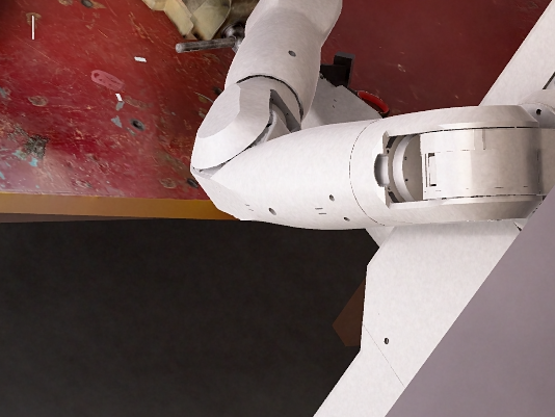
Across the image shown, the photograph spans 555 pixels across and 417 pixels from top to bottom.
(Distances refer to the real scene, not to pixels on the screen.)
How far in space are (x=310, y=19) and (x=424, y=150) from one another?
0.597 meters

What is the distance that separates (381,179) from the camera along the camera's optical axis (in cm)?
291.0

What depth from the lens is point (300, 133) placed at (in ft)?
9.963

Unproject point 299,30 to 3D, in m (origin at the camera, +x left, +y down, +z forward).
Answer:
(-0.027, -0.212, 3.364)

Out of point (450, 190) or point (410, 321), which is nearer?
point (450, 190)

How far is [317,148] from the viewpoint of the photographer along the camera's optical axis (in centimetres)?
298.3

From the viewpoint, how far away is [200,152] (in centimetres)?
317.7

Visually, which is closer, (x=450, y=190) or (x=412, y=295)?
(x=450, y=190)

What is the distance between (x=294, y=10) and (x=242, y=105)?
0.254 meters

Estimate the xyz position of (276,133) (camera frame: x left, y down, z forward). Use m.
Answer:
(0.001, -0.084, 3.167)

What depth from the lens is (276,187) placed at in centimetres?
302.9

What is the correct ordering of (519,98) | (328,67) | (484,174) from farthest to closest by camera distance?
(328,67), (519,98), (484,174)

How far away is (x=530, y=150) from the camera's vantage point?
282.5cm

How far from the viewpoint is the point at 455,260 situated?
3.066 metres

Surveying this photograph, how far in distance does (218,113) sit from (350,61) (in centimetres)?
54.7

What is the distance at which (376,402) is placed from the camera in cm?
316.4

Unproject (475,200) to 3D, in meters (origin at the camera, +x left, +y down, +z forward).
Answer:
(-0.197, -0.008, 2.801)

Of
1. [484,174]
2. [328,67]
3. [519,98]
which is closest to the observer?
[484,174]

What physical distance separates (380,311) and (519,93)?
0.322 m

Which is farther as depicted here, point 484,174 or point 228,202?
point 228,202

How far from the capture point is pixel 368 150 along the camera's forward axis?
2.909 meters

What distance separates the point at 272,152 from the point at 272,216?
7.3 centimetres

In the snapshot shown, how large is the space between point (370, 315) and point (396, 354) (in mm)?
59
